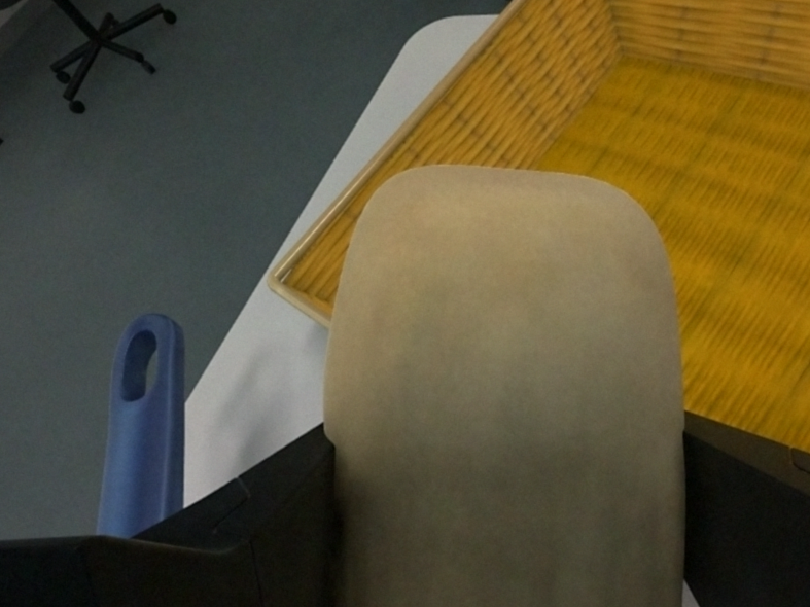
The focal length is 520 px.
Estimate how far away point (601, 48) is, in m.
0.318
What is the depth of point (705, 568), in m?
0.080
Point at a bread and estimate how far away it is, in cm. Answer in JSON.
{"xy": [453, 394], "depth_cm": 8.0}
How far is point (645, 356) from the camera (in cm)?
8.1
